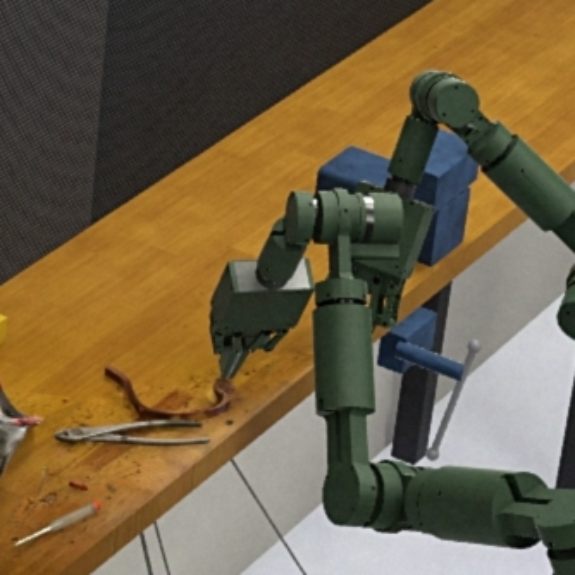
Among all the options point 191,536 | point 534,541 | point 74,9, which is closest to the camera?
point 534,541

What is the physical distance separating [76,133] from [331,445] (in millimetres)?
1058

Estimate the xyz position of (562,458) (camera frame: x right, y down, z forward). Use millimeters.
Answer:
(476, 297, 5522)

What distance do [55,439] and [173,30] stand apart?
29.74 inches

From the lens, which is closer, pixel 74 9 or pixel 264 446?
pixel 74 9

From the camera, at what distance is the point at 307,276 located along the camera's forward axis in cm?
347.0

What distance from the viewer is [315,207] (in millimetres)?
3332

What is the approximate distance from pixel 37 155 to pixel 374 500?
1069 millimetres

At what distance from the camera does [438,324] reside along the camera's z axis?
5.56 metres

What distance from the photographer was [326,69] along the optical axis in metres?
4.88

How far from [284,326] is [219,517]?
1687mm

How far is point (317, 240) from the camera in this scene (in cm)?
334.9

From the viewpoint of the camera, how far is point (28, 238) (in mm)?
4225

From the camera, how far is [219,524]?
5194mm

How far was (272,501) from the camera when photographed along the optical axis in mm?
5360

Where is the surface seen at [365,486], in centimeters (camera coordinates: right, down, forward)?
(8.0, 20.4, 326.4)

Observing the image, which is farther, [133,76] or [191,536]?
[191,536]

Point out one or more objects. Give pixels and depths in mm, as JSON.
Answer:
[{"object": "silver pliers", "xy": [83, 434], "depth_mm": 3883}, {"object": "brown strap", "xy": [224, 391], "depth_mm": 3999}]
